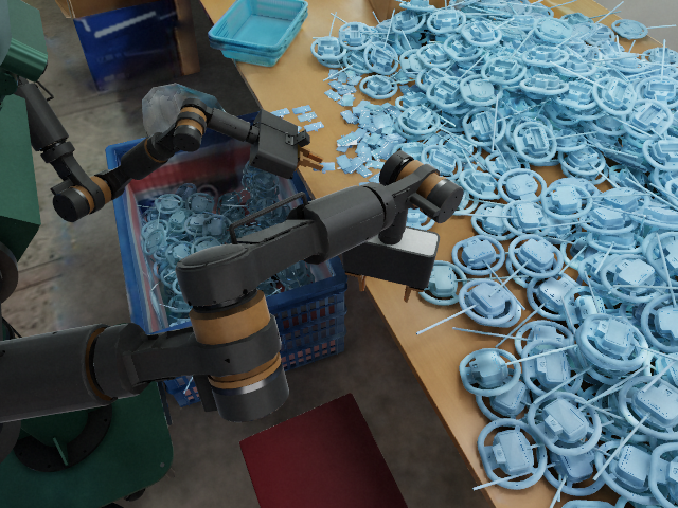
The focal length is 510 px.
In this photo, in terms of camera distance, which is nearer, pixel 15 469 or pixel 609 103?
pixel 609 103

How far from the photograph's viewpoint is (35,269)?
1994 millimetres

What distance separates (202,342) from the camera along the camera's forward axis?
0.425 m

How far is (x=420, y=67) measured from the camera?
1.368 metres

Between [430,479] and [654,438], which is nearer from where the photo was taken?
[654,438]

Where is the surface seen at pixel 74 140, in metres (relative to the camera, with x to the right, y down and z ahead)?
(-1.271, -0.548, 2.468)

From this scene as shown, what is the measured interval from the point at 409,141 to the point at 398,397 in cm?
84.2

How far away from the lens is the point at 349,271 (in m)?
0.824

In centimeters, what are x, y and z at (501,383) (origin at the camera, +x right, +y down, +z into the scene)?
(27.0, 21.5, 85.2)

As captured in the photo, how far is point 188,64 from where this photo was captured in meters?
2.757

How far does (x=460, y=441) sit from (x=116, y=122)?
236.2 cm

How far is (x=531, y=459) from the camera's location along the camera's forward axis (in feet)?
2.595

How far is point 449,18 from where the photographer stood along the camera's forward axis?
1386 millimetres

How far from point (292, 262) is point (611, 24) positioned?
1.609 m

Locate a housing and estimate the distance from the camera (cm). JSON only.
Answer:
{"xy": [524, 119], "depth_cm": 121.4}

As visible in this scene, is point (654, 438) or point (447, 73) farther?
point (447, 73)

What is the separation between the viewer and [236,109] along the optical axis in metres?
2.611

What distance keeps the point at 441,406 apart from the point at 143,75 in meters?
2.498
